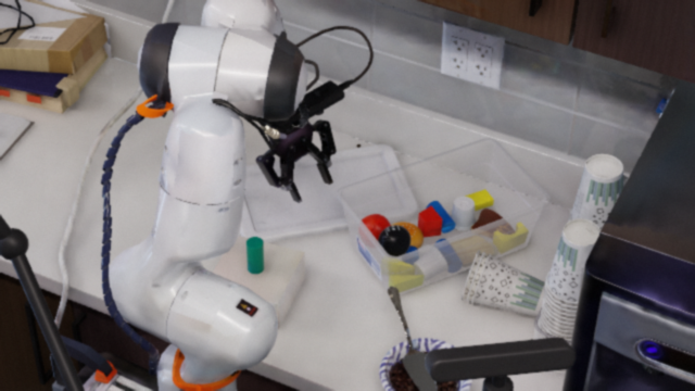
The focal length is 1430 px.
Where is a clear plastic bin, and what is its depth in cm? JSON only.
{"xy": [441, 175], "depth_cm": 260.8}
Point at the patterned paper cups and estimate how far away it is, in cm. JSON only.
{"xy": [518, 297], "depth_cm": 241.7}
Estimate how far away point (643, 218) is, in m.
1.989
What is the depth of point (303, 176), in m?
2.703
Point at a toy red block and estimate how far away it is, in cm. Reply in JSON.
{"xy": [433, 218], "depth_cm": 256.9}
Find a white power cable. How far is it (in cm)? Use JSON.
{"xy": [76, 209], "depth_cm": 260.2}
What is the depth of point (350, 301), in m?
2.476
